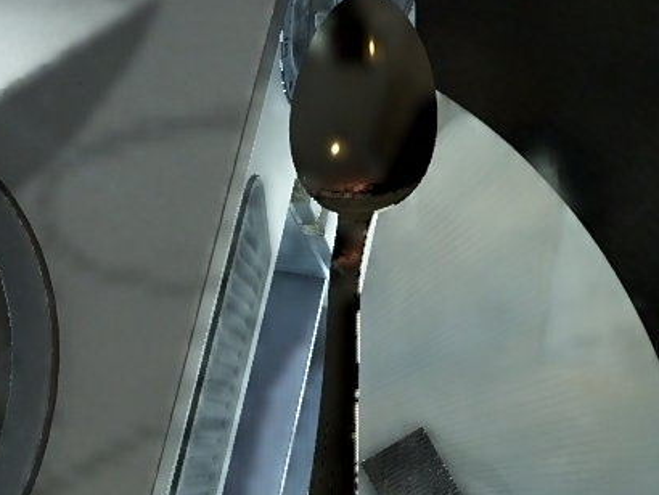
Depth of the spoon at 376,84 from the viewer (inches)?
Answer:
6.2 inches
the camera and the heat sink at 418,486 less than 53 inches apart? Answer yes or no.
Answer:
Yes
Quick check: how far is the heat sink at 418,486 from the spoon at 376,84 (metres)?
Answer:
0.488 metres
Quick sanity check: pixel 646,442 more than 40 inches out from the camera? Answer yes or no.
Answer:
No
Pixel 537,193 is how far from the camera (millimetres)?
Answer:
647 millimetres
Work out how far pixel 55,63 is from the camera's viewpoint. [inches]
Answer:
8.4 inches
